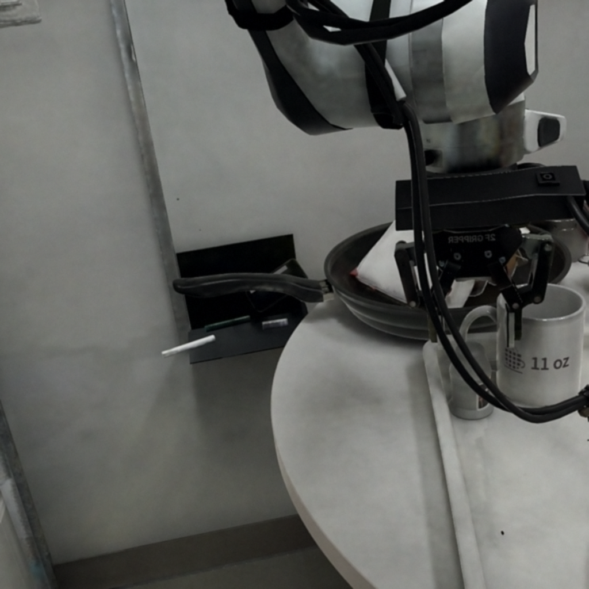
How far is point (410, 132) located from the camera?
0.452 meters

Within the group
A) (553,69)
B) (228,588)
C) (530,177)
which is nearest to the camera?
(530,177)

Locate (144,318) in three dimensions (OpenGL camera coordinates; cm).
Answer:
(-26.5, -4.3, -125.0)

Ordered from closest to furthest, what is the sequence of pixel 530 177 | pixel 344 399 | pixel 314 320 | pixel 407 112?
1. pixel 407 112
2. pixel 530 177
3. pixel 344 399
4. pixel 314 320

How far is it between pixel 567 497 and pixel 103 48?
884 millimetres

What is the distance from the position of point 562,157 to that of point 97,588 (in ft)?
4.100

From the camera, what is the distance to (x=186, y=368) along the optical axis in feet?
4.277

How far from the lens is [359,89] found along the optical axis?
18.29 inches

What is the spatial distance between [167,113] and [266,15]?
745 mm

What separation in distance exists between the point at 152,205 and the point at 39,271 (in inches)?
8.79

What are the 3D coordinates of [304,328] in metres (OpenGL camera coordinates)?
(0.013, -0.043, -0.908)

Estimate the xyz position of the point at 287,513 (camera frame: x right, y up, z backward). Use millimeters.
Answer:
(-15, -460, -1481)

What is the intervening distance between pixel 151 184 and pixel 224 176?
0.388ft

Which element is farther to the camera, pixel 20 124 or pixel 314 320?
pixel 20 124

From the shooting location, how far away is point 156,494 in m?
1.408

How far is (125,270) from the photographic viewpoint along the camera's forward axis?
120.8cm

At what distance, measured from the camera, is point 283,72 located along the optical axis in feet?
1.509

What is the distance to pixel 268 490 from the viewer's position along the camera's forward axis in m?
1.449

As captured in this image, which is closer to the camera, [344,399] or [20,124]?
[344,399]

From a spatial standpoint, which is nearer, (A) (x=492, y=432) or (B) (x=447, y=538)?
(B) (x=447, y=538)

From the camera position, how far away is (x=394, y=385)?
76.5 centimetres

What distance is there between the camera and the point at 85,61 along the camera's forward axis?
106.5 centimetres

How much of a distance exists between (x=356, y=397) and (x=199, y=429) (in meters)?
0.675
